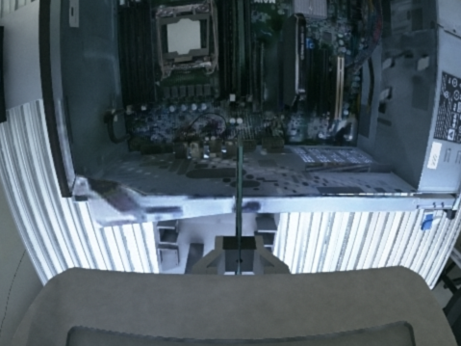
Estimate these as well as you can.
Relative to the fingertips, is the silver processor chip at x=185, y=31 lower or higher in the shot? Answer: higher
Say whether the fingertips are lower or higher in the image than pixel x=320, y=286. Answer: higher
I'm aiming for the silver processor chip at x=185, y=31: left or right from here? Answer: left
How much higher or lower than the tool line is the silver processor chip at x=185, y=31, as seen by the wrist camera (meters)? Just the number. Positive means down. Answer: -0.168
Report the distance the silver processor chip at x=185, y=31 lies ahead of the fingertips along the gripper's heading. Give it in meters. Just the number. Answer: 0.190
